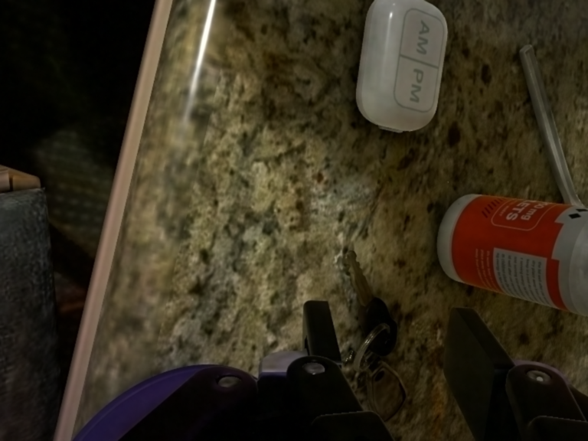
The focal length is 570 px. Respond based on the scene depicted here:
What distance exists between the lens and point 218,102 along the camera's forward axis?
0.226 m

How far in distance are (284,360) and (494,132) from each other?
24.2 cm

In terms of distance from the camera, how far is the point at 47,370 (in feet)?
1.748

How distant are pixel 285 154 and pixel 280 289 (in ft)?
0.197

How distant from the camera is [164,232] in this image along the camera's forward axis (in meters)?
0.222

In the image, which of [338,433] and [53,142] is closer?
[338,433]

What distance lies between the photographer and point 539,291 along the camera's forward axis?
0.878ft

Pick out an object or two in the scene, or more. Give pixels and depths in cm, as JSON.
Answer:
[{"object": "orange bottle", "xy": [532, 251], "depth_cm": 26.5}, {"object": "spoon", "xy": [541, 115], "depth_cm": 34.6}, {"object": "small keys", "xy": [379, 321], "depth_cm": 28.4}]

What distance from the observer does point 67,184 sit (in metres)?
1.126

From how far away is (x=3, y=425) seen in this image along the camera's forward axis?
19.92 inches

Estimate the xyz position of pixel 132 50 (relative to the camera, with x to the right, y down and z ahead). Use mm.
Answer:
(-328, -345, 1163)

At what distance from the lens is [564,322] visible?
404mm

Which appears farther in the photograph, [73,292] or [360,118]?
[73,292]

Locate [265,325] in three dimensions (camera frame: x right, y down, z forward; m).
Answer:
(-0.013, 0.047, 0.254)

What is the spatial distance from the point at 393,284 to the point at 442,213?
4.9cm

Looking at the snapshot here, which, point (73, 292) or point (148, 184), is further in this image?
point (73, 292)

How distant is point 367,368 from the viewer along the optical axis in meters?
0.289

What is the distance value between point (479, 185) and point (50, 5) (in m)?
1.000
